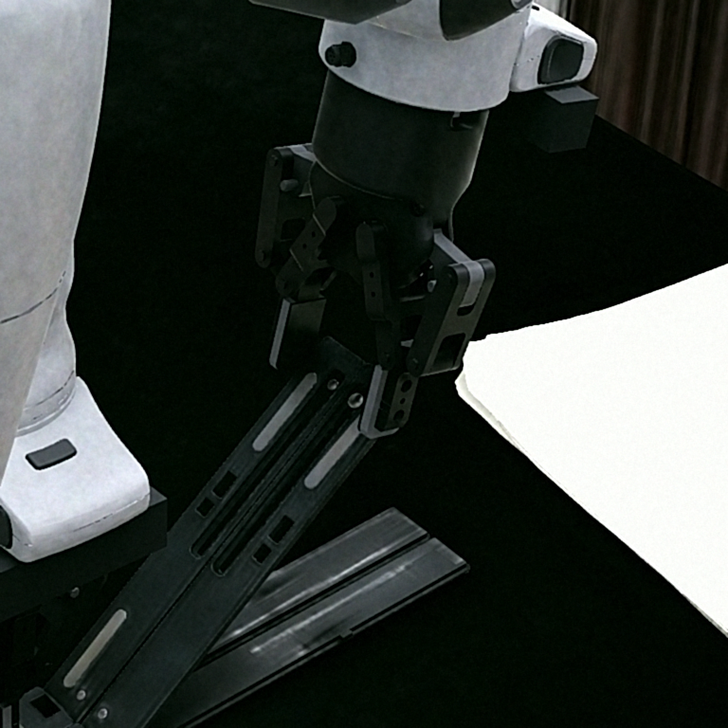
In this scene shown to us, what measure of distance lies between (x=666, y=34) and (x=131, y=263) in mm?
708

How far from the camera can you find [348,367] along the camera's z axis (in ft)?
4.294

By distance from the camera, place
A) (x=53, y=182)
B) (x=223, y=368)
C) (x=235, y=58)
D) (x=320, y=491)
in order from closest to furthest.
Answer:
(x=53, y=182), (x=320, y=491), (x=223, y=368), (x=235, y=58)

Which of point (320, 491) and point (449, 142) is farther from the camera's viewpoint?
point (320, 491)

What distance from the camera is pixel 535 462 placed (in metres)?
1.468

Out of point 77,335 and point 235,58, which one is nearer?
point 77,335

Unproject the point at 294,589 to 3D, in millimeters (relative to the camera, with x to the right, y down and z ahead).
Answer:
(-35, 113, 1374)

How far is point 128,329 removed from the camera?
1.570m

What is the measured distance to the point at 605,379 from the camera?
1.525 meters

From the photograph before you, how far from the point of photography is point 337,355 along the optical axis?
131.5cm

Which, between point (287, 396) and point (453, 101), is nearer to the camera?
point (453, 101)

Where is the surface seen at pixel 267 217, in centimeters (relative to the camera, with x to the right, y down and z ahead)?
(-4.6, -7.0, 129.7)

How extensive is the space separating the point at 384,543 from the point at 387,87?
0.303m

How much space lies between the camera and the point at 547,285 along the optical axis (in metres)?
1.612

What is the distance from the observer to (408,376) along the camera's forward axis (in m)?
1.258

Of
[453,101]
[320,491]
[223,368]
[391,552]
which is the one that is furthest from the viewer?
[223,368]

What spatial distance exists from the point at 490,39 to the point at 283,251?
176mm

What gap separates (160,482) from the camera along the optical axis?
4.783ft

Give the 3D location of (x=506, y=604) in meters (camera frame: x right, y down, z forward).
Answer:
(0.072, 0.122, 1.382)

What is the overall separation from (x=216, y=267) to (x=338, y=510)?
0.781 ft

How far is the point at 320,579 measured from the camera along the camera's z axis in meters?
1.379

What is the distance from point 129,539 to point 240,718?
196mm

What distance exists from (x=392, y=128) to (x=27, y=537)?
250mm
